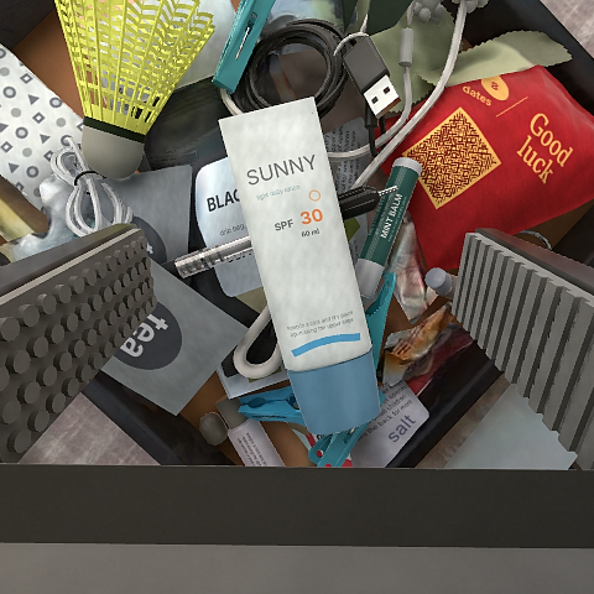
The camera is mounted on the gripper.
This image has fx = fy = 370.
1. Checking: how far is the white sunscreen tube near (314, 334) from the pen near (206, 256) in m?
about 0.064 m
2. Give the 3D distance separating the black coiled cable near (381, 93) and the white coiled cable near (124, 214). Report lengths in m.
about 0.135 m
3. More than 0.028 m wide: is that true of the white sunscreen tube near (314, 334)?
yes
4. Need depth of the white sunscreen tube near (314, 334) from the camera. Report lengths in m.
about 0.156 m
